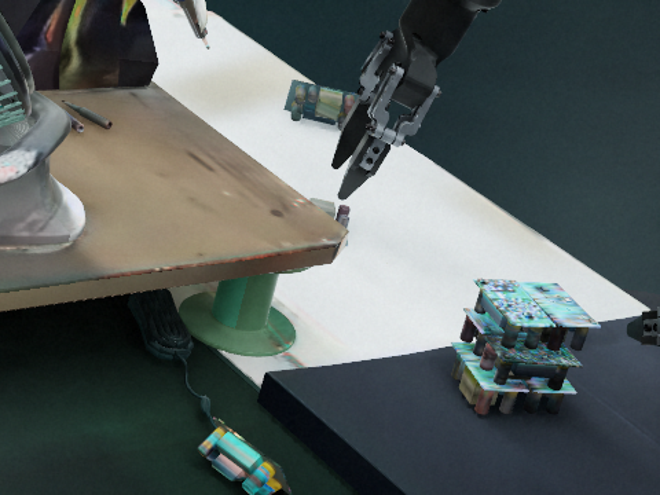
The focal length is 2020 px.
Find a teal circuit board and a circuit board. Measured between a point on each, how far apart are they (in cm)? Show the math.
Teal circuit board: pixel (567, 314), depth ≈ 135.4 cm
Circuit board: pixel (239, 459), depth ≈ 124.7 cm
Offset across the image ≈ 23.7 cm
Depth offset = 135.4 − 124.7 = 10.7 cm
Straight-line distance = √(offset across the image² + depth offset²) = √(23.7² + 10.7²) = 26.0 cm
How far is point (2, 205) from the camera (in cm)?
127.9
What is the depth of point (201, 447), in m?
1.261
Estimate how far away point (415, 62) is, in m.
1.512
